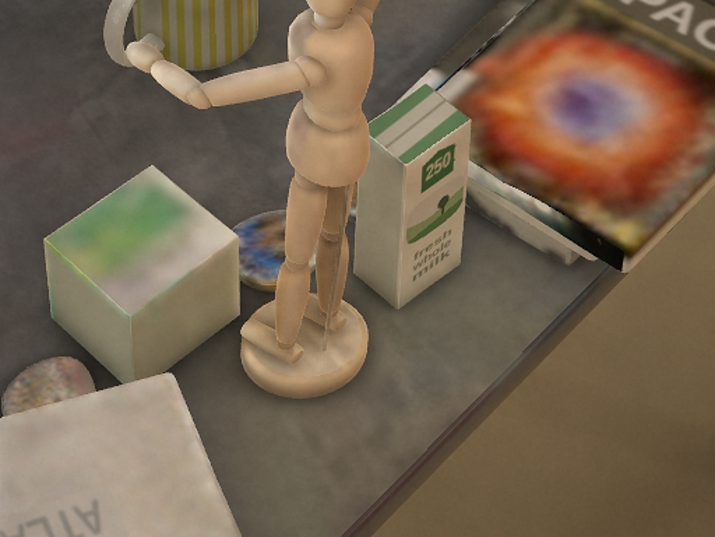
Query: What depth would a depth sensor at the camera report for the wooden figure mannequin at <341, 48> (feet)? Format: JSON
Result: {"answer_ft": 4.6}
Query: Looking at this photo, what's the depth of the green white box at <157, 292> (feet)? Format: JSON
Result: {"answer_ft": 5.2}
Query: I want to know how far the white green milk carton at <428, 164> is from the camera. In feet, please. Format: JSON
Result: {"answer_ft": 5.2}
